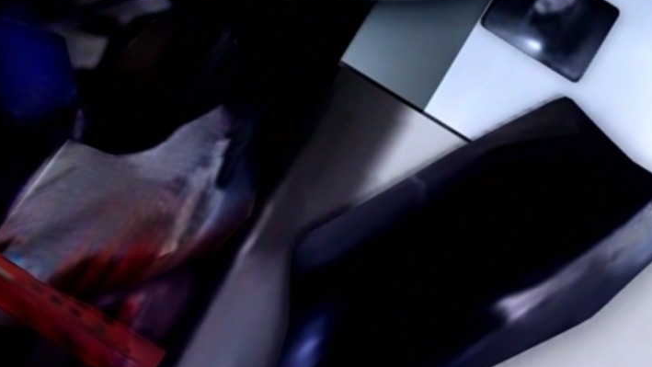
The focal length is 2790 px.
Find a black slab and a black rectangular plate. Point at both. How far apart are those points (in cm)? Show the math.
Black slab: at (426, 294), depth: about 198.3 cm
Black rectangular plate: at (543, 12), depth: about 203.5 cm
Difference across the image: about 21.9 cm
Depth difference = 203.5 - 198.3 = 5.2 cm
Total distance = sqrt(difference across the image^2 + depth difference^2) = sqrt(21.9^2 + 5.2^2) = 22.5 cm
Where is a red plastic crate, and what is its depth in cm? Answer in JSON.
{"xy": [32, 300], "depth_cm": 215.0}
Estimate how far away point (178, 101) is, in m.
2.315
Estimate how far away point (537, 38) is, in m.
2.033
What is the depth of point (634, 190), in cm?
201.2
